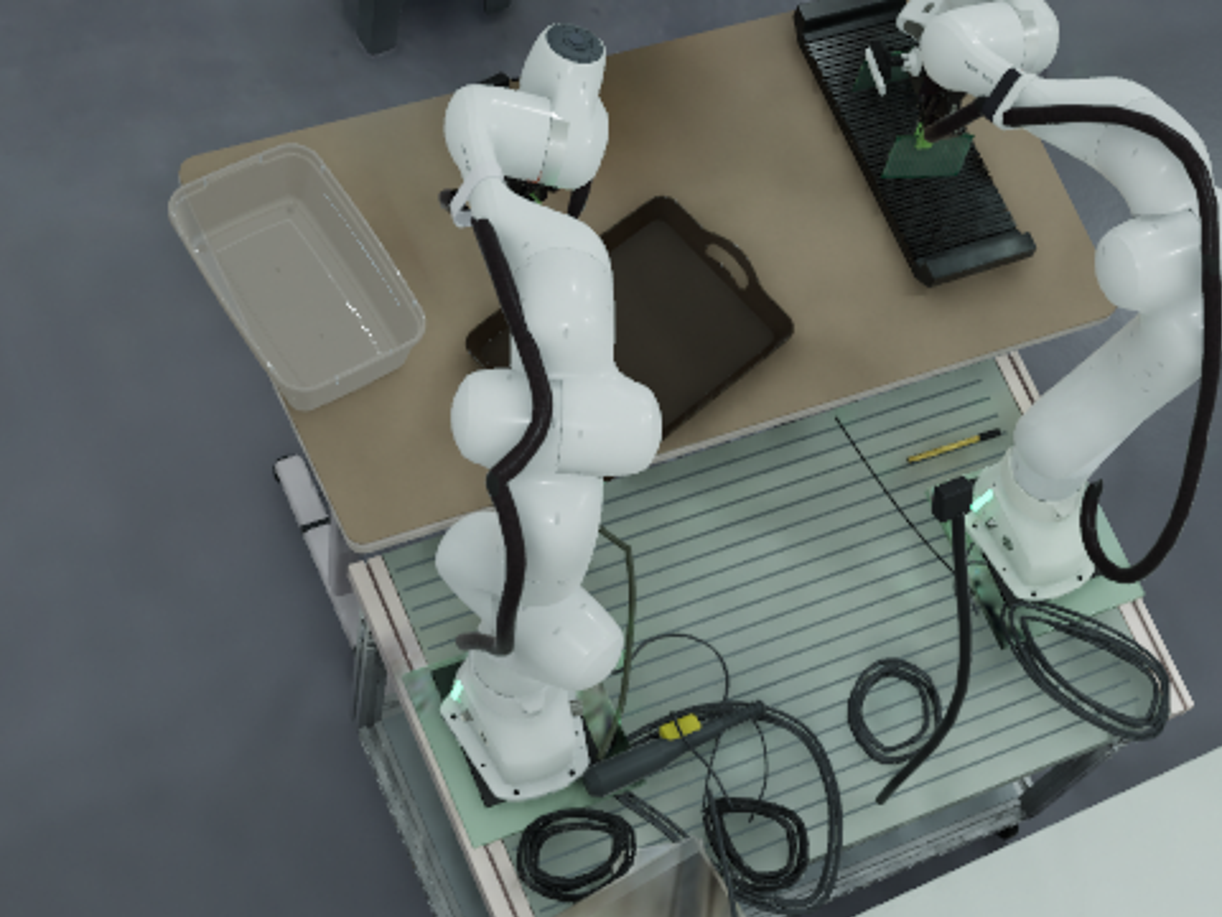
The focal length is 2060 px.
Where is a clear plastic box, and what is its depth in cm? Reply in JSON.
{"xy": [263, 205], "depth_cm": 278.7}
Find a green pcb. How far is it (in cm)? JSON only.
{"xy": [902, 166], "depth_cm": 292.2}
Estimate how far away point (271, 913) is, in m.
3.44
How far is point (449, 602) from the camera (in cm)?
283.7
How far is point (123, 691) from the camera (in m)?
3.50
